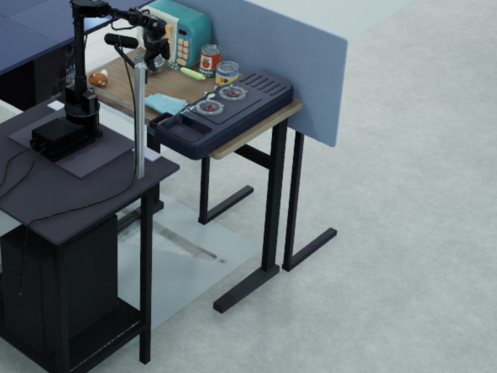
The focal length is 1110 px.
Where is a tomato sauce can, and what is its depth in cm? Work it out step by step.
Location: (213, 51)
Opposite edges: (208, 77), (211, 44)
Size in the image = sqrt((211 - 208)^2 + (77 - 44)^2) = 33 px
True size ≈ 10.6 cm
Distance from the camera = focal length * true size / size in the image = 1110 * 10.6 / 33 = 356.5 cm
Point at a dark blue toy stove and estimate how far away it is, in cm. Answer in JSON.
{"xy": [232, 112], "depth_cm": 320.8}
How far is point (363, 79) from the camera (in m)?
4.818
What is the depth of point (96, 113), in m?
3.119
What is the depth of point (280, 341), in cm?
343.5
